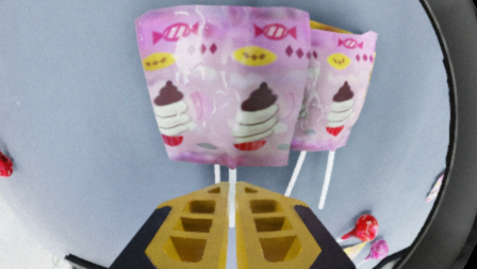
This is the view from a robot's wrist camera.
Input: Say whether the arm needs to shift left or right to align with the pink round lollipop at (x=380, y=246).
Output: Right
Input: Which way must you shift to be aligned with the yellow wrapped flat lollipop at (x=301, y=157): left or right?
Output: Right
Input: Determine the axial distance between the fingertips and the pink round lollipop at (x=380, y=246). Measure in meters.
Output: 0.009 m
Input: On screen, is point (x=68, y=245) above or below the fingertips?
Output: Below
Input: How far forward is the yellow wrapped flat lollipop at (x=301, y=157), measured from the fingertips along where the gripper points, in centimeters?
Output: 1.7 cm
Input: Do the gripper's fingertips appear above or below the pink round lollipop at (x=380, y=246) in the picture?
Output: Above
